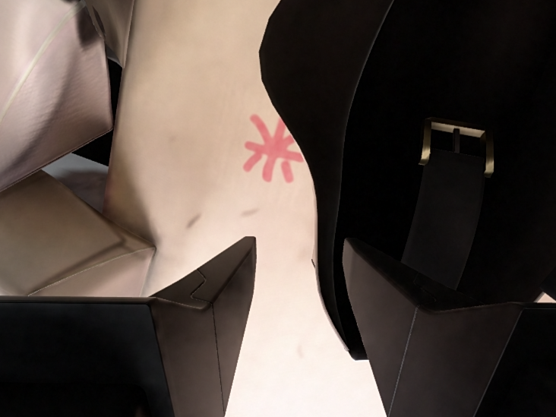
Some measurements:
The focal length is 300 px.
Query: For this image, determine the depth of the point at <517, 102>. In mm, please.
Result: 198 mm.
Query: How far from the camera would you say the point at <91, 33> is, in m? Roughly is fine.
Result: 0.20 m from the camera.
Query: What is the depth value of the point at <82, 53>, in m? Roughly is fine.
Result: Maybe 0.21 m.
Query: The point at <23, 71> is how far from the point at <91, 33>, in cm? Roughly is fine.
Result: Somewhere around 5 cm.
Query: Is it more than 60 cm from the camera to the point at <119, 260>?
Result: no
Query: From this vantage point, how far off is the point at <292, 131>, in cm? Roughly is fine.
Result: Estimated at 12 cm.
